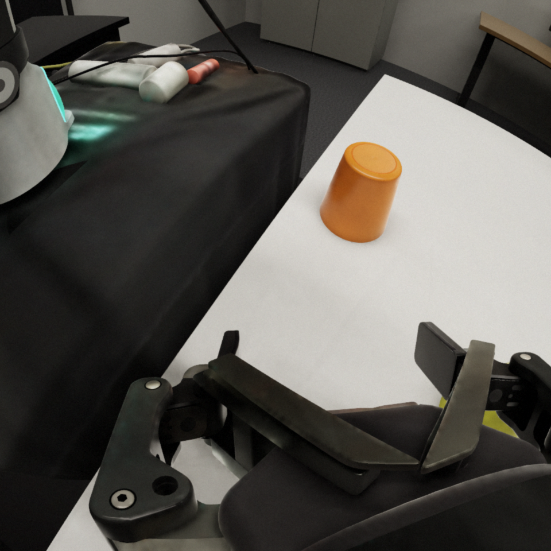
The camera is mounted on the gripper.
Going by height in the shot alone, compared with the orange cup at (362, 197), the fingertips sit lower.
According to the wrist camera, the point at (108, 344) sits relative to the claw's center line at 0.053 m down.
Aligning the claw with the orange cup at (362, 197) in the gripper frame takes 0.060 m to the right and 0.061 m up.
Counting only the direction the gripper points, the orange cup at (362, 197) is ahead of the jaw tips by 0.163 m.
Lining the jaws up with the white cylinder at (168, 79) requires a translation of 0.149 m to the left and 0.209 m up.
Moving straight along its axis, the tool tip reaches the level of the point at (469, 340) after 0.119 m.
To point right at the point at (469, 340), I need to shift 0.172 m to the right and 0.070 m down.
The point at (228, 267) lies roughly 0.295 m from the fingertips.
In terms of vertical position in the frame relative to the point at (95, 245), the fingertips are further down.
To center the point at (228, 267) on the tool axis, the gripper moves 0.078 m to the left and 0.034 m down.
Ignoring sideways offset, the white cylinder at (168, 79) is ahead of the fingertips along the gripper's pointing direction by 0.269 m.
